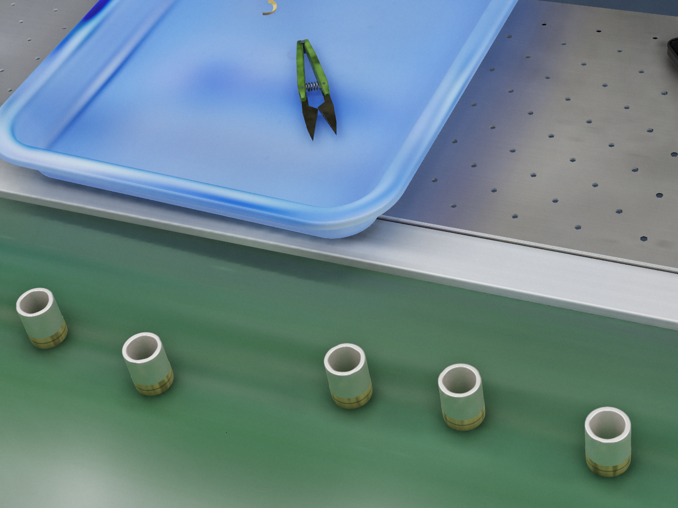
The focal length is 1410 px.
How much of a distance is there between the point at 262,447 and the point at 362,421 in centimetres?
5.7

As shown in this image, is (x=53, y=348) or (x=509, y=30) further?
(x=509, y=30)

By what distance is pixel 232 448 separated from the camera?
0.782 meters

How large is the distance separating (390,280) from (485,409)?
11.6cm

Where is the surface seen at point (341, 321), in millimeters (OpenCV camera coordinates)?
(1, 40, 834)

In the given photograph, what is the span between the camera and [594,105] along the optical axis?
3.068 ft

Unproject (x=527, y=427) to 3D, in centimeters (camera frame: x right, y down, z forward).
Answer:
(10.2, 9.4, 76.2)

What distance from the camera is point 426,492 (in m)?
0.743

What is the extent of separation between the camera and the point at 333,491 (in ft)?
2.469

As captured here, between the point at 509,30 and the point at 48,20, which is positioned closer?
the point at 509,30

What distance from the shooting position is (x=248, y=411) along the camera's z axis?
31.39 inches

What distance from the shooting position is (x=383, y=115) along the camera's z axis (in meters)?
0.952

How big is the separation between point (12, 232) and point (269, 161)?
0.578 ft

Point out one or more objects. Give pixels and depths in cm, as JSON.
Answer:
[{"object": "green handled snips", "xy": [303, 45], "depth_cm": 101.1}, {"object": "sleeve", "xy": [463, 402], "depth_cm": 74.7}]

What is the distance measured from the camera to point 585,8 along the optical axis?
1.014 metres

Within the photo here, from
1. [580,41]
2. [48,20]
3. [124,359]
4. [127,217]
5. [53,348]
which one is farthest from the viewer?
[48,20]

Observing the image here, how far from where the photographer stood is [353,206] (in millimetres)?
840

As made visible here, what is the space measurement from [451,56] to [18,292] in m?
0.340
